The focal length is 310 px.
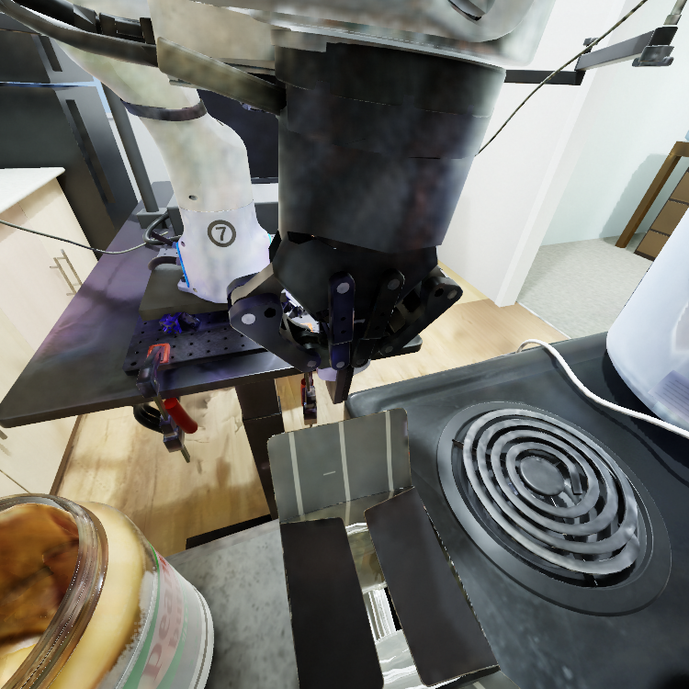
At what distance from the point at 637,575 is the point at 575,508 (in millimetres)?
52

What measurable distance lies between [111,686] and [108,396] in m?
0.375

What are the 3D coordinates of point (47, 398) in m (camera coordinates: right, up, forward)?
(-0.392, -0.071, 0.416)

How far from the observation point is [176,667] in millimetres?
178

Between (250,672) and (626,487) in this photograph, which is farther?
(626,487)

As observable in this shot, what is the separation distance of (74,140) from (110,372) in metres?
1.640

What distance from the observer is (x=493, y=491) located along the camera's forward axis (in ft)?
0.890

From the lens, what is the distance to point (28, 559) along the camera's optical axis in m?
0.166

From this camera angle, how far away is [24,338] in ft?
3.498

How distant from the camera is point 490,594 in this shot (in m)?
0.226

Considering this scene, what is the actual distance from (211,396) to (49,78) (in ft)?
4.890

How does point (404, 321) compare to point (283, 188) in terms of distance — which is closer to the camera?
point (283, 188)

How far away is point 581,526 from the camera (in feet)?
0.824

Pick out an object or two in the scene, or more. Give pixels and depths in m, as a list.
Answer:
- burner element [538, 479]: 0.285 m
- open tea box [331, 457]: 0.182 m

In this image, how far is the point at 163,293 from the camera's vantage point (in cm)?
52.9

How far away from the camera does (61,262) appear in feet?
4.510

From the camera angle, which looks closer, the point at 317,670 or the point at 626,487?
the point at 317,670

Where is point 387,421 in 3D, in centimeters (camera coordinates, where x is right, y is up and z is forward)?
(2.6, -4.5, 18.6)
